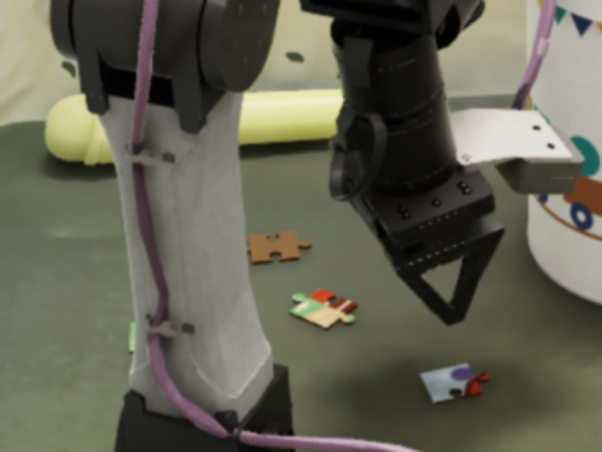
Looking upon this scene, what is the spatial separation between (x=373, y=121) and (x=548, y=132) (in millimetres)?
142

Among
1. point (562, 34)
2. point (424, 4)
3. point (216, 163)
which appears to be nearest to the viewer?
point (216, 163)

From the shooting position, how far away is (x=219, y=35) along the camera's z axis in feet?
5.022

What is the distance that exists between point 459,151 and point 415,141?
46 mm

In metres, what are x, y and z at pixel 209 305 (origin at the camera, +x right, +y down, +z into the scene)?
(-0.046, 0.040, 1.642)

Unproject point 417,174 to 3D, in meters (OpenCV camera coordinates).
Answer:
(0.066, -0.029, 1.869)

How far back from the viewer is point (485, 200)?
1.868 m

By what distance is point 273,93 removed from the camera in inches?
86.72

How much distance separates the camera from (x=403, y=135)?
1.850 m

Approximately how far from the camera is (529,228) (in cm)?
209.4

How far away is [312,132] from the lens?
2199mm

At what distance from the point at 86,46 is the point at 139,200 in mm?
86

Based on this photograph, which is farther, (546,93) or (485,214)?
(546,93)

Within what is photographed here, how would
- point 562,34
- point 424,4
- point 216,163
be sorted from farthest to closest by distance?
point 562,34
point 424,4
point 216,163

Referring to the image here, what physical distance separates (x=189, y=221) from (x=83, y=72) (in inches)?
3.67

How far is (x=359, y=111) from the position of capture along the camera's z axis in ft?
6.060

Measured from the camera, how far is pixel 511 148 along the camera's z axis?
74.58 inches

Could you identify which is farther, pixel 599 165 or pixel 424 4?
pixel 599 165

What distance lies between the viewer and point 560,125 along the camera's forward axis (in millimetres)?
2000

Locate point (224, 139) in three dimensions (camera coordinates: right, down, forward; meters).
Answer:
(-0.037, -0.042, 1.604)

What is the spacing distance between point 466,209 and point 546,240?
0.660 feet

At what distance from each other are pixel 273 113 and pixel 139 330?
21.35 inches

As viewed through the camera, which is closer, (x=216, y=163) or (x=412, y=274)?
(x=216, y=163)
